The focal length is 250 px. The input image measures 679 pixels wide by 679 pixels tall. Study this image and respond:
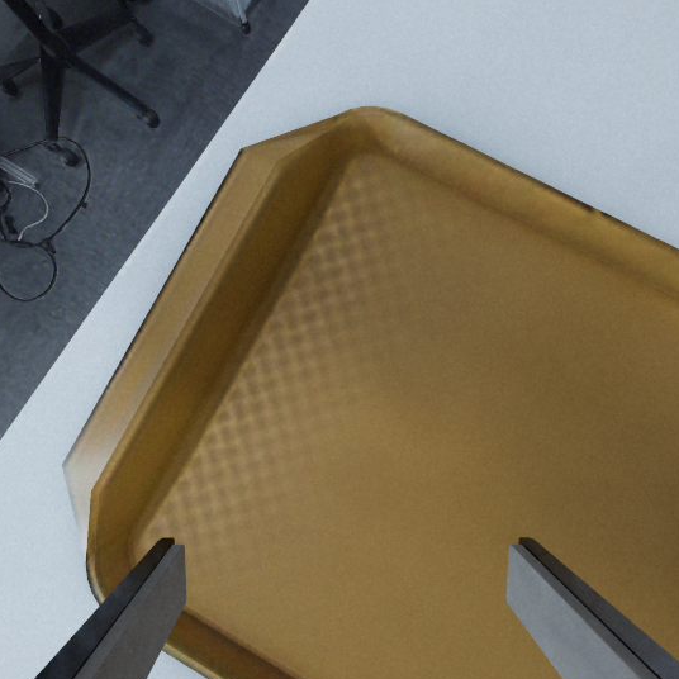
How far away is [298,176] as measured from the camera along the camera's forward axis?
136 millimetres

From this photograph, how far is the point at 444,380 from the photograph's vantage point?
0.480 feet

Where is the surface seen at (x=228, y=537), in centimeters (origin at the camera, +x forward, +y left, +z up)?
(12.5, 6.5, -11.4)

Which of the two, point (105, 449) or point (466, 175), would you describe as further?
point (466, 175)

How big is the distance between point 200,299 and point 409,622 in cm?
20.3

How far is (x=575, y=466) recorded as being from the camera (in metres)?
0.14

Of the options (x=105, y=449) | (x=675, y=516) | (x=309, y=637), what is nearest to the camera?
(x=105, y=449)

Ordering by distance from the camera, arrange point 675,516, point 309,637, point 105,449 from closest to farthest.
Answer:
point 105,449 < point 309,637 < point 675,516

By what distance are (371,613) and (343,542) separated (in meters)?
0.04

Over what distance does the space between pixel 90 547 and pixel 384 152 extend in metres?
0.27

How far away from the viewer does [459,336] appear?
15.1cm

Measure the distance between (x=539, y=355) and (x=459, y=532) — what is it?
0.11 metres

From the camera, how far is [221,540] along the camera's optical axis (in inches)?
4.91

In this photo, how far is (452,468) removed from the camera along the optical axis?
0.14m

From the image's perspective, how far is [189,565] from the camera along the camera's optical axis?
4.78 inches

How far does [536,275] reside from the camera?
0.16m

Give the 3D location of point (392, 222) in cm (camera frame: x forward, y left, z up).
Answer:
(15.8, -2.8, 6.6)

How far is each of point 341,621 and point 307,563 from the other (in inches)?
1.44

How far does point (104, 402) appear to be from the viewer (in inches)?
4.10

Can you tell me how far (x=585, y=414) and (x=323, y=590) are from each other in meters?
0.18

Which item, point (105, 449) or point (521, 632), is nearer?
point (105, 449)

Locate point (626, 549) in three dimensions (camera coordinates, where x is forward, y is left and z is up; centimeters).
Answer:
(14.0, -15.5, -11.7)
